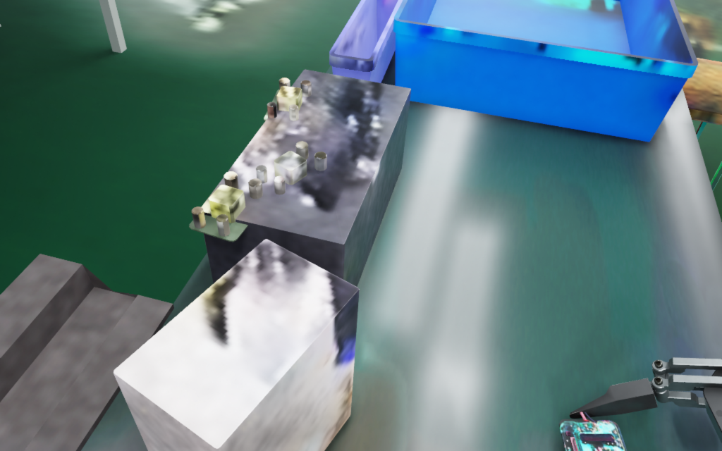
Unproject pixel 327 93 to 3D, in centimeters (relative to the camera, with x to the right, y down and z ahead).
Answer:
(-3.4, -13.5, 58.3)

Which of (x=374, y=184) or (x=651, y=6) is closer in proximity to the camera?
(x=374, y=184)

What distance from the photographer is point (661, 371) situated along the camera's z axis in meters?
0.41

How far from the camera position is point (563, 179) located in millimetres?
669

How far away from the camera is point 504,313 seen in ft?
1.70

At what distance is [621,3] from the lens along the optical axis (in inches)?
41.52

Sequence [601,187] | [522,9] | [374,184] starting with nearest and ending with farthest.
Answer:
[374,184] → [601,187] → [522,9]

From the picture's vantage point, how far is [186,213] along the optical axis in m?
1.65

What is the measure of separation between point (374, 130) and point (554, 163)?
0.27 metres

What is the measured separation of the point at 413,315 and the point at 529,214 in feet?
0.65

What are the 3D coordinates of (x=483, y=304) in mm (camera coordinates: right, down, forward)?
(112, 72, 525)

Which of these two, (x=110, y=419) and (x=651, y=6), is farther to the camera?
(x=651, y=6)

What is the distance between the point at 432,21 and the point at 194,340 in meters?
0.80

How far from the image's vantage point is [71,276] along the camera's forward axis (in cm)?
48.7

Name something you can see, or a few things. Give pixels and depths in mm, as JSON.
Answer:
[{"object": "white carton", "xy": [209, 363], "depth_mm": 295}]

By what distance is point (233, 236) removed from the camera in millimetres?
430

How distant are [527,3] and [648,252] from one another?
24.73 inches

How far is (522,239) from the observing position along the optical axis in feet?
1.94
